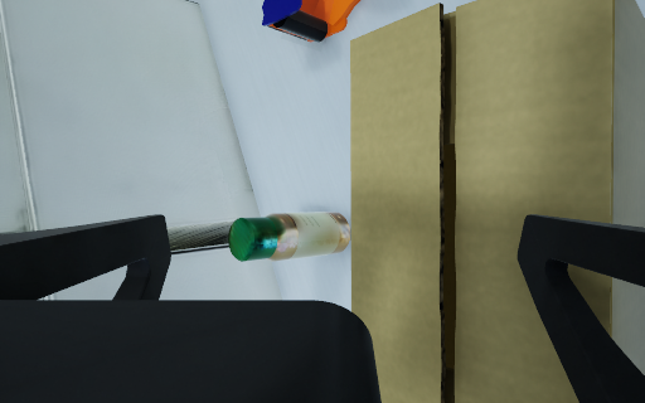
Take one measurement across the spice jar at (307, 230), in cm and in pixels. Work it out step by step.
True size ≈ 3.5 cm
Opposite edges: (307, 212), (308, 256)
Size in pixels = √((308 - 307)² + (256 - 212)²) = 44 px
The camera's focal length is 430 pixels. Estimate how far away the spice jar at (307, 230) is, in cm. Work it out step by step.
Depth = focal length · true size / size in pixels = 430 · 3.5 / 44 = 34.2 cm
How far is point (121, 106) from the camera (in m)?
0.40
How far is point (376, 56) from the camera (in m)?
0.19
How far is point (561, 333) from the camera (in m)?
0.10
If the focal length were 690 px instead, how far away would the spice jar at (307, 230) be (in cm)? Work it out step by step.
Depth = focal length · true size / size in pixels = 690 · 3.5 / 44 = 54.9 cm
